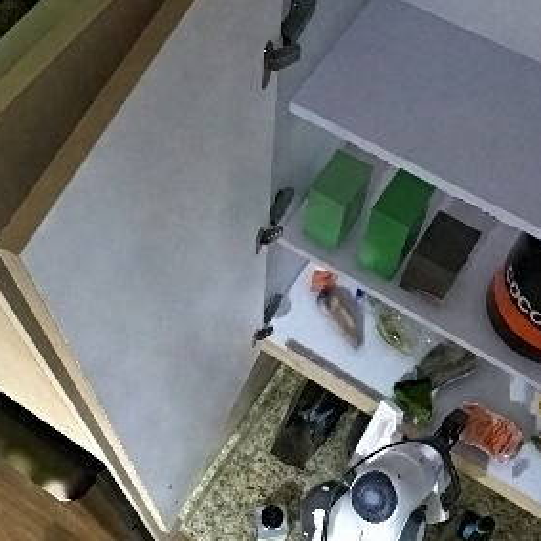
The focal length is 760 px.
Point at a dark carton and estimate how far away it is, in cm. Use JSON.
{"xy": [425, 278], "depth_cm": 113.3}
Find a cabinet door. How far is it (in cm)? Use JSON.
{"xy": [157, 318], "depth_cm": 78.4}
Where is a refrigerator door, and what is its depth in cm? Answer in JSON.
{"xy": [31, 457], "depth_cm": 123.4}
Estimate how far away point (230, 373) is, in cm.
132.7
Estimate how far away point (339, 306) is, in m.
1.495
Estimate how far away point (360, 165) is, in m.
1.137
